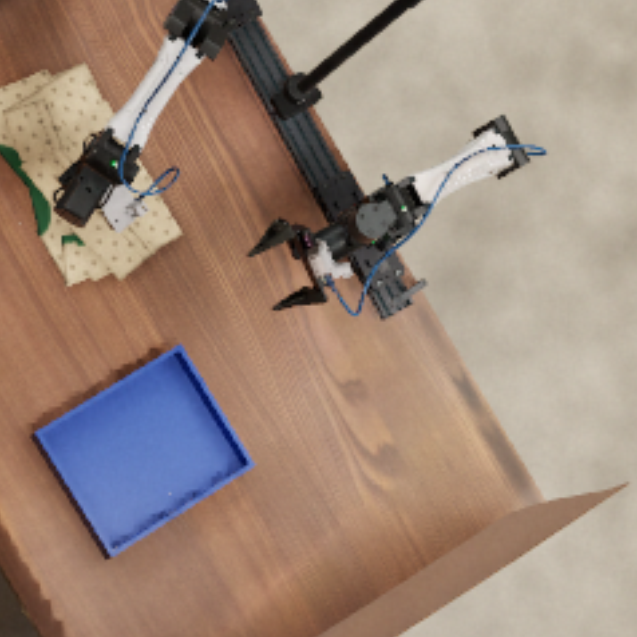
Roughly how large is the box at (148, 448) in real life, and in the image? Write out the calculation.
Physical span ≈ 29.0 cm
Endpoints: (69, 497), (218, 405)
Span in the image = √((218 − 69)² + (497 − 405)²) = 175 px
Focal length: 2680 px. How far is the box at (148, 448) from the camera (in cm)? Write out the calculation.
Distance from the camera = focal length × physical span ÷ span in the image = 2680 × 29.0 ÷ 175 = 444.1 cm
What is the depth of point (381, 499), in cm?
441.9
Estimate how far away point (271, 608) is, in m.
4.32
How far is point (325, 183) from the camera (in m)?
4.45
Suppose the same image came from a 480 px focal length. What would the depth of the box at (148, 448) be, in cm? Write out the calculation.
Distance from the camera = focal length × physical span ÷ span in the image = 480 × 29.0 ÷ 175 = 79.5 cm
